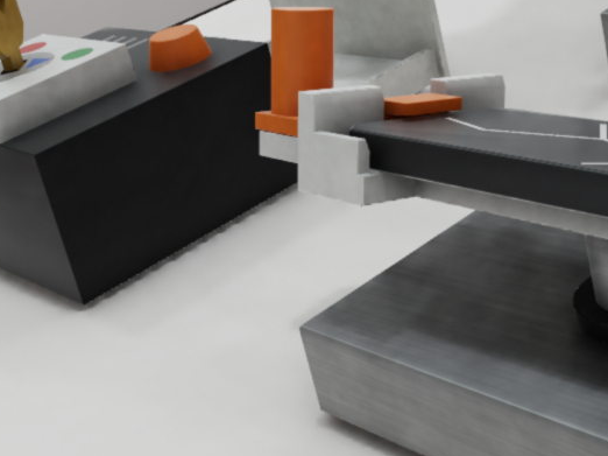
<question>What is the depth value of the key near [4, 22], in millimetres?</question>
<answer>430 millimeters</answer>
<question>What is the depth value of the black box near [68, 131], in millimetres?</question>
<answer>404 millimeters</answer>
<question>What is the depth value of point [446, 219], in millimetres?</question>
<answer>411 millimeters</answer>
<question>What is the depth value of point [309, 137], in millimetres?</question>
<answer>293 millimeters</answer>
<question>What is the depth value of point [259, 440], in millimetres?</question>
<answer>322 millimeters</answer>
